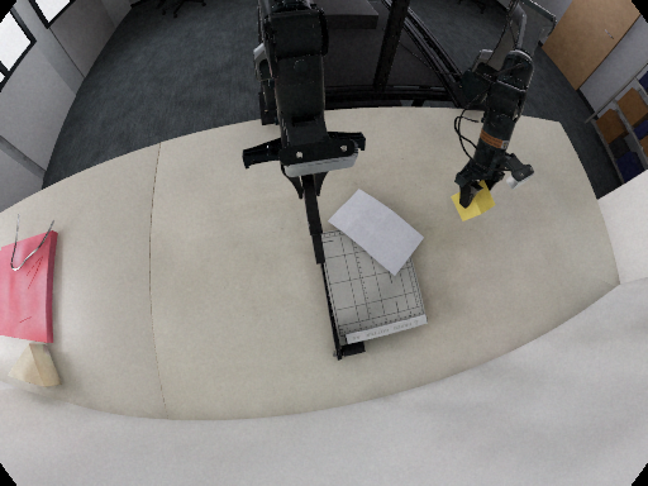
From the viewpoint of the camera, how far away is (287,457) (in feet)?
1.014

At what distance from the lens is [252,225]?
563 millimetres

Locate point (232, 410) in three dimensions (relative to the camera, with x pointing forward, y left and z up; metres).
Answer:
(0.452, 0.186, -0.340)

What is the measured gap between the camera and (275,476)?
0.263m

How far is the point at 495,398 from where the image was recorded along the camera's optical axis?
0.340 meters

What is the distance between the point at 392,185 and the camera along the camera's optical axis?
23.76 inches

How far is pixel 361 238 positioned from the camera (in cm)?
52.2

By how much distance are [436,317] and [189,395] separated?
54.9 centimetres

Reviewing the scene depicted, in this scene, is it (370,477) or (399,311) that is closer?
(370,477)

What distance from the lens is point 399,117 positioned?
66.7 cm

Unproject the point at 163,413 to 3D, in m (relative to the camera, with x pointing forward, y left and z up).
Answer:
(0.438, 0.353, -0.375)

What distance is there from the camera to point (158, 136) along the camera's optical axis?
4.956ft

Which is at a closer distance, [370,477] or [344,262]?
[370,477]

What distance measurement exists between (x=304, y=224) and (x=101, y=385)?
0.652 meters

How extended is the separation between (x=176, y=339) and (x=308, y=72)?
1.777ft

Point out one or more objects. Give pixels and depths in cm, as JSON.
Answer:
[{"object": "white paper", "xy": [372, 223], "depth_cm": 53.4}, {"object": "beige block", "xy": [48, 376], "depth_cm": 38.4}, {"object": "yellow cube", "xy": [482, 203], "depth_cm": 47.6}]

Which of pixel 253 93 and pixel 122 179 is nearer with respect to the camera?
pixel 122 179

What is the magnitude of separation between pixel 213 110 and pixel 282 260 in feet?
5.049
